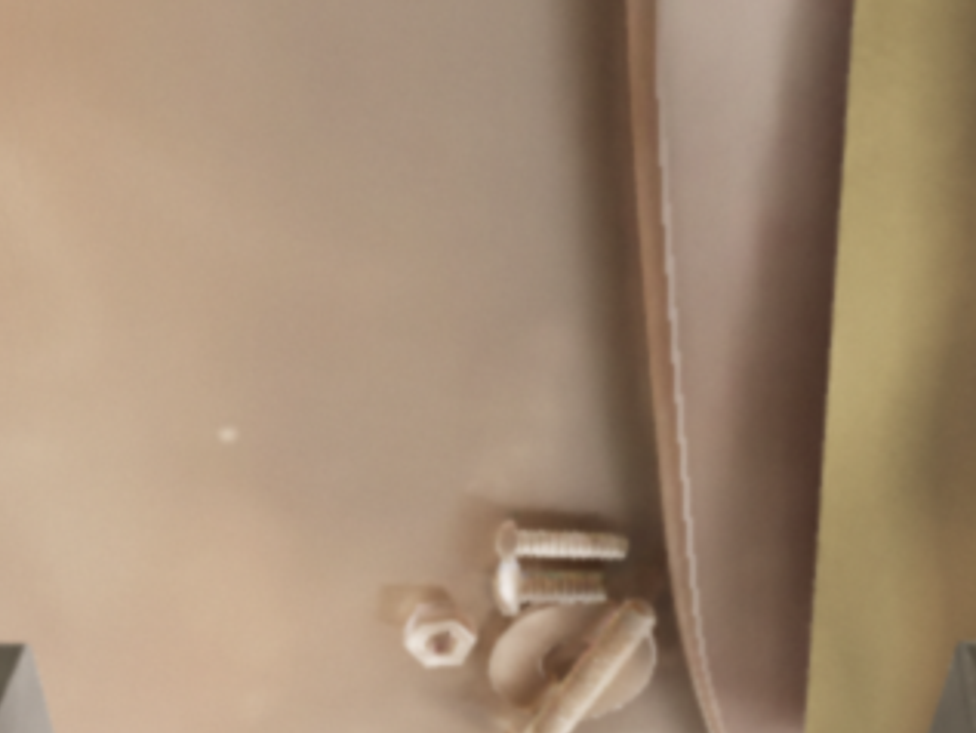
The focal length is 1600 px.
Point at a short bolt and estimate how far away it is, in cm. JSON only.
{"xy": [518, 592], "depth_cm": 20.6}
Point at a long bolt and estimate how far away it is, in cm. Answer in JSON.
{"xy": [546, 731], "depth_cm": 21.9}
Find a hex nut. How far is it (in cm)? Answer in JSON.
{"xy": [414, 642], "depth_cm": 21.3}
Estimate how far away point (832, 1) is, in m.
0.162
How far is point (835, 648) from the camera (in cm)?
19.6
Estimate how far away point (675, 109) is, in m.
0.167
